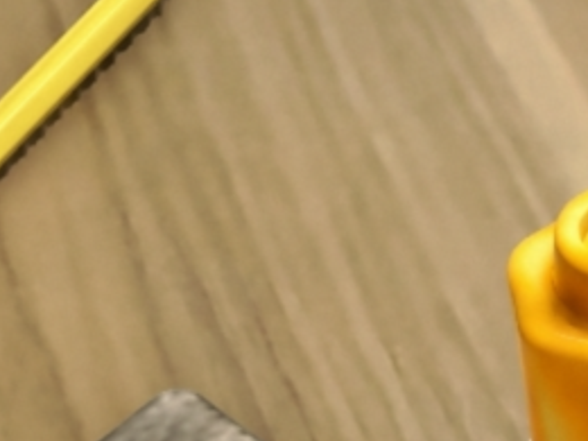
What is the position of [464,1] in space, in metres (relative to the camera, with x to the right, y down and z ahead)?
(0.030, -0.039, 0.447)

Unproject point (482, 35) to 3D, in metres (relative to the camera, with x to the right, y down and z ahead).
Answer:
(0.033, -0.032, 0.440)

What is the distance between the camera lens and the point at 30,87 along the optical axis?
0.431 meters

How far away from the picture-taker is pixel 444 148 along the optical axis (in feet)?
1.384

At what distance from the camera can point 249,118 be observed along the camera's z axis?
431 mm

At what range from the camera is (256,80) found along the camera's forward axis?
0.438m

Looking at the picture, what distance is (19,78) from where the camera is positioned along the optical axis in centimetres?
44.4

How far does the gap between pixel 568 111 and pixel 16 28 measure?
0.101m

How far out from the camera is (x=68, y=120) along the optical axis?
43.5cm

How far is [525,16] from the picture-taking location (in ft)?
1.452

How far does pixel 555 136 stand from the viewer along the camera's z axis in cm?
42.1

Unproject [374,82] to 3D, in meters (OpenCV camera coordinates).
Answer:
(0.014, -0.024, 0.435)

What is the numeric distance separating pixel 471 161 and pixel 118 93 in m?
0.064

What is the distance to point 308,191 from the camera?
41.8 centimetres
